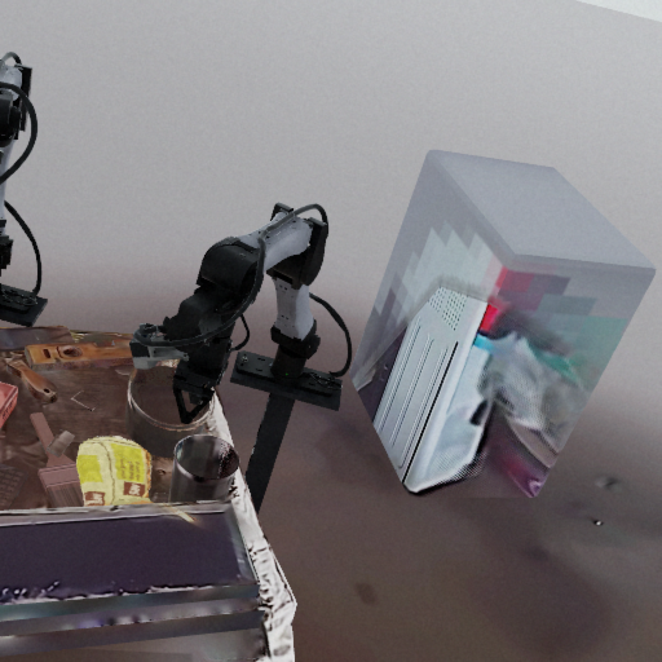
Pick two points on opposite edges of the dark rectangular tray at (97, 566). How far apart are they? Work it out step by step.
Actual size: about 19.9 cm
Edge pixels: (118, 505), (133, 641)
Size in pixels = sqrt((133 - 118)^2 + (641 - 505)^2) = 137 px
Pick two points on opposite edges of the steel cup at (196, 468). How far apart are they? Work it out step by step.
Actual size: about 9.6 cm
Edge pixels: (173, 466), (235, 474)
Size in pixels = sqrt((235 - 173)^2 + (474 - 466)^2) = 63 px
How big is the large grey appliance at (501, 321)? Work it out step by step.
Actual size: about 105.2 cm
Edge pixels: (440, 497), (556, 169)
Size in pixels = sqrt((556 - 440)^2 + (497 - 169)^2) = 348 px
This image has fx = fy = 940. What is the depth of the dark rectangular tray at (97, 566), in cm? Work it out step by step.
Distance = focal length * actual size / size in pixels = 940 * 19.9 / 137 = 136.5 cm
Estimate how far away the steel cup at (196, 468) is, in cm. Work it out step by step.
Distance = focal length * actual size / size in pixels = 940 * 9.6 / 63 = 143.2 cm
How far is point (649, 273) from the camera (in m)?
2.496
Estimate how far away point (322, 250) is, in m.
1.573
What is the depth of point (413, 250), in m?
2.827
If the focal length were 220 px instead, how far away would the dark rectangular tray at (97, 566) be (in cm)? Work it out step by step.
Distance = focal length * actual size / size in pixels = 220 * 19.9 / 137 = 32.0 cm
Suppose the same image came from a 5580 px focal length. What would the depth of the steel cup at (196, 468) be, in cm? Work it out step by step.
Distance = focal length * actual size / size in pixels = 5580 * 9.6 / 63 = 850.3 cm
